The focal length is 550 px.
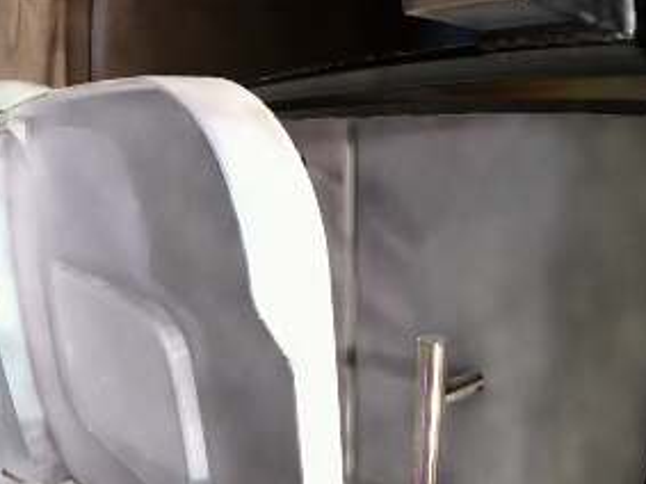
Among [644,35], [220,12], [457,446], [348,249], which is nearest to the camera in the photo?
[644,35]

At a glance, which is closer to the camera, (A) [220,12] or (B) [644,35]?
(B) [644,35]

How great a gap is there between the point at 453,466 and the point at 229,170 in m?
0.186

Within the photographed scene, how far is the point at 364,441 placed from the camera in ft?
0.945

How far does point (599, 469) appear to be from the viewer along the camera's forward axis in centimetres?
17.0

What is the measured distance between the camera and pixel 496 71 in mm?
181

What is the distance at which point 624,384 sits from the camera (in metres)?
0.161

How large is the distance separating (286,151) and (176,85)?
0.031 metres

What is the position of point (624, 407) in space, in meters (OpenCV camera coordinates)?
(0.101, 0.056, 0.161)

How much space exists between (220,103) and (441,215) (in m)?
0.127

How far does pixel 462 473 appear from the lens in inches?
8.98

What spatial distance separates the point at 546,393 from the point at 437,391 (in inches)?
1.65

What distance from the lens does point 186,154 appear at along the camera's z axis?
163 millimetres

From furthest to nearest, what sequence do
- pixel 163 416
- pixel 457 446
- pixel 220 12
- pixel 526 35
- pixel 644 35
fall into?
pixel 220 12
pixel 457 446
pixel 163 416
pixel 526 35
pixel 644 35

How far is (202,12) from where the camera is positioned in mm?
323

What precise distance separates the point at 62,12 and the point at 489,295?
841 mm

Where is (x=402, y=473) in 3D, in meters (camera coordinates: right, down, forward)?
(0.040, 0.118, 0.263)

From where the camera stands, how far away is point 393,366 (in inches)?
10.25

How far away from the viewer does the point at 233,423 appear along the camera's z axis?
0.175 meters

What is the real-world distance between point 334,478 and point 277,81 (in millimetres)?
190

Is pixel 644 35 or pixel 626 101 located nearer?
pixel 644 35

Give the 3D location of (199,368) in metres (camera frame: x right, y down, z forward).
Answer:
(-0.043, 0.044, 0.187)
